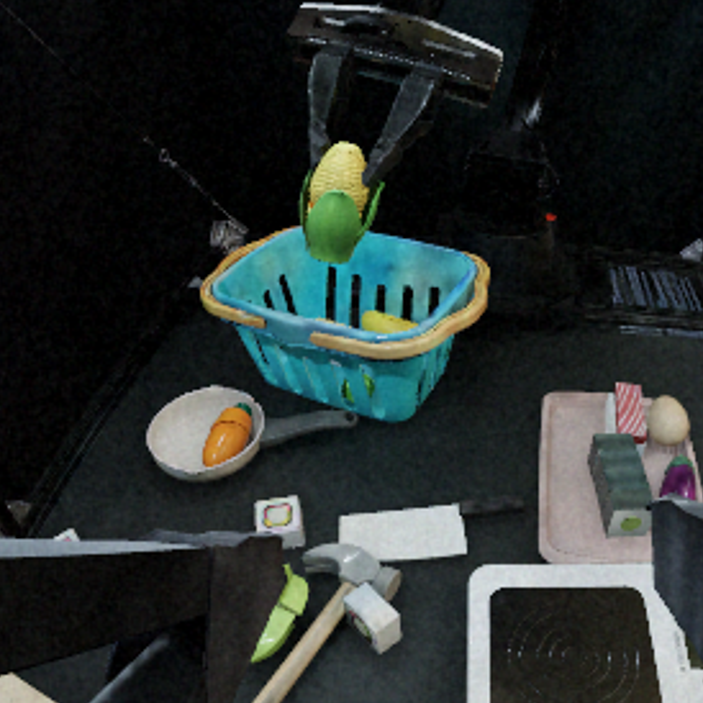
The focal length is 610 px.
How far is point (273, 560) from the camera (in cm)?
9.5
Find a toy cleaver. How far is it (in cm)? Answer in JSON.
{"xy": [360, 529], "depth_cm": 50.0}
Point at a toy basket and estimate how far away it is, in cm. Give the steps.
Location: (291, 257)
Edges: (203, 284), (451, 343)
Span in the image = sqrt((451 - 203)^2 + (343 - 284)^2) = 255 px
Actual span ≈ 26.0 cm
Depth = focal length * actual span / span in the image = 610 * 26.0 / 255 = 62.2 cm
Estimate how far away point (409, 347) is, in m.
0.492
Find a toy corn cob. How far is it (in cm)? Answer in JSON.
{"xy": [329, 239], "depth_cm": 38.5}
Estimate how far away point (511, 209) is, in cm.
69.6
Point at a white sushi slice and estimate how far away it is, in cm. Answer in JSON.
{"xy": [373, 624], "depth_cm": 39.4}
